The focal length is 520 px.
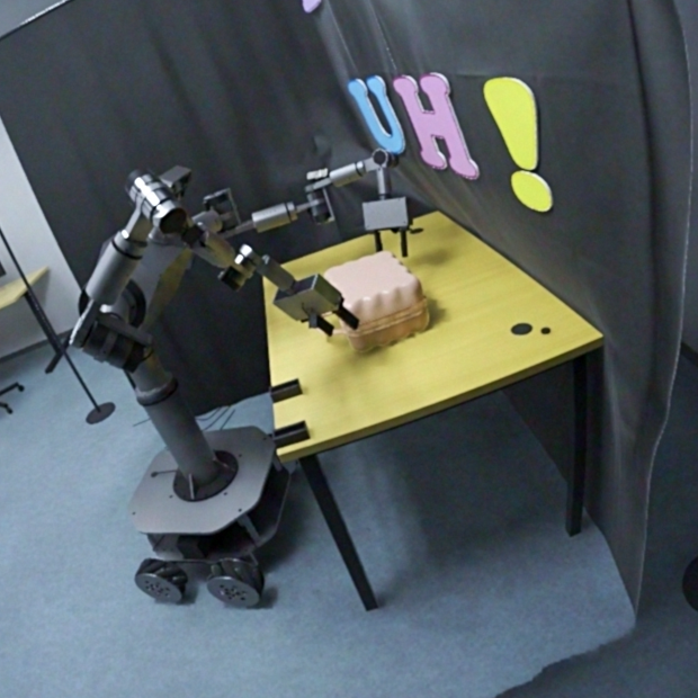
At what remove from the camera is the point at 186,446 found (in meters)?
1.605

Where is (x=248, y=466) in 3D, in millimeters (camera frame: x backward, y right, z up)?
(-1743, -339, -407)

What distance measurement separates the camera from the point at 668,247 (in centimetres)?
69.8

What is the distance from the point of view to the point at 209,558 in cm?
161.5

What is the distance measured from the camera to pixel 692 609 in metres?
1.134

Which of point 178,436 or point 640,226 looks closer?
point 640,226

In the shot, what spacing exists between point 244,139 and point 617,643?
2.263 meters

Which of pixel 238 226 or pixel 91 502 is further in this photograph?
pixel 91 502

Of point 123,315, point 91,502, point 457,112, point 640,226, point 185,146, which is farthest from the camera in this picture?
point 91,502

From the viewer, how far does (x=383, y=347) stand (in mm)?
1345

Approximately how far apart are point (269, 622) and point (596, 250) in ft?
4.655

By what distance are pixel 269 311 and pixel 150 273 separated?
23.96 inches

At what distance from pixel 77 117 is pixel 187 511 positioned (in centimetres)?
169.0

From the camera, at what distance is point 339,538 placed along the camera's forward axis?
1295mm

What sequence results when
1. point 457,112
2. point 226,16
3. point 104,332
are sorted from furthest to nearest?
point 226,16
point 457,112
point 104,332

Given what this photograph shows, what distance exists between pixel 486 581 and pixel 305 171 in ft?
5.897

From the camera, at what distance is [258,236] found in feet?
7.729

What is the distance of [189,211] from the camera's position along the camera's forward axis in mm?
2208

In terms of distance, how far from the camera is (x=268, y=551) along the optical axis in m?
1.800

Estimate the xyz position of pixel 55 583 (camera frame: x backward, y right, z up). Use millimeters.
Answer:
(-1830, -1210, -1033)

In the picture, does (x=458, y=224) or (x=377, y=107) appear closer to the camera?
(x=377, y=107)

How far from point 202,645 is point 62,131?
6.947ft

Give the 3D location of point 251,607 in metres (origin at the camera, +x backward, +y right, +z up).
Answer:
(-1.594, -0.300, -0.873)
